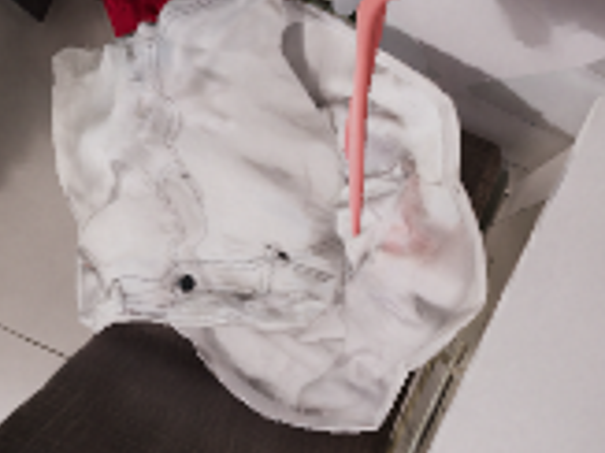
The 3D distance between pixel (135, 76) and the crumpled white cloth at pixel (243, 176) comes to 14.1cm.
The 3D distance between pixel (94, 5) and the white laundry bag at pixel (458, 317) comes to 100.4cm.
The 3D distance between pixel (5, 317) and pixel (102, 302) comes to 77.4cm.
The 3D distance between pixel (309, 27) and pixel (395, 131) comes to 13.0cm.
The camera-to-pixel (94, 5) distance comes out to 181.3cm.
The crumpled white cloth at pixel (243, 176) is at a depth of 106.8cm.
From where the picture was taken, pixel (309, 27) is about 103.4cm away.
